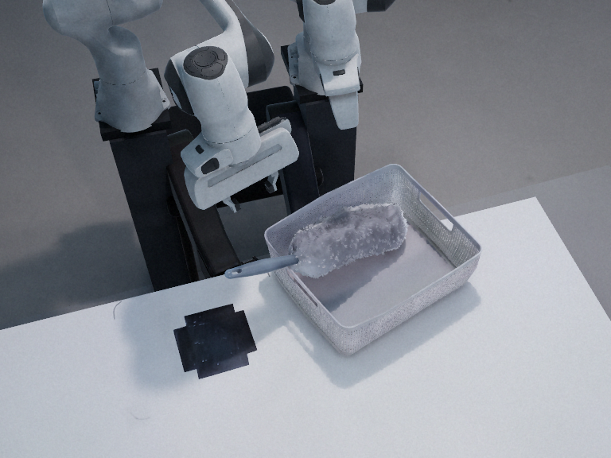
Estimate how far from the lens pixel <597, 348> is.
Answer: approx. 1.53 m
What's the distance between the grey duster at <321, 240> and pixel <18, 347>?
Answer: approx. 0.62 m
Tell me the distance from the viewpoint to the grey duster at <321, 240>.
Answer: approx. 1.50 m
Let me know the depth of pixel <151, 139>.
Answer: approx. 2.00 m
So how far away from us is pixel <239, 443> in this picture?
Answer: approx. 1.43 m
